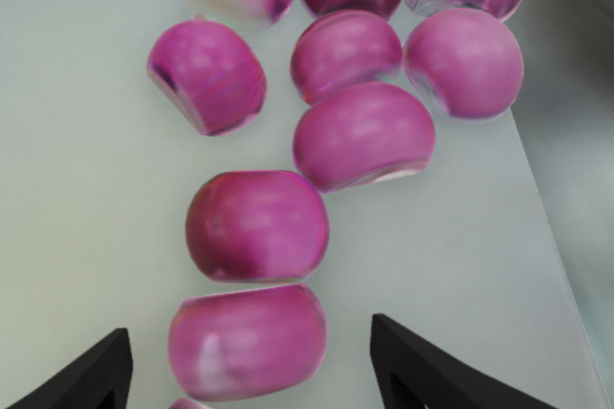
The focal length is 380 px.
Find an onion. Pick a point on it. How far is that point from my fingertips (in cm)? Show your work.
Where the fingertips would meet: pixel (251, 338), depth ≈ 10.7 cm
Onion: pixel (237, 340), depth ≈ 10.2 cm
Ahead = object depth − fingertip depth = 10.2 − 10.7 = -0.5 cm
Right of the fingertips ≈ -0.4 cm
Down from the fingertips ≈ -0.2 cm
Distance = √(ahead² + right² + down²) = √((-0.5)² + (-0.4)² + (-0.2)²) = 0.7 cm
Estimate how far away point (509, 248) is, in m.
0.14
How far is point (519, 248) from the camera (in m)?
0.14
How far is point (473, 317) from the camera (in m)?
0.13
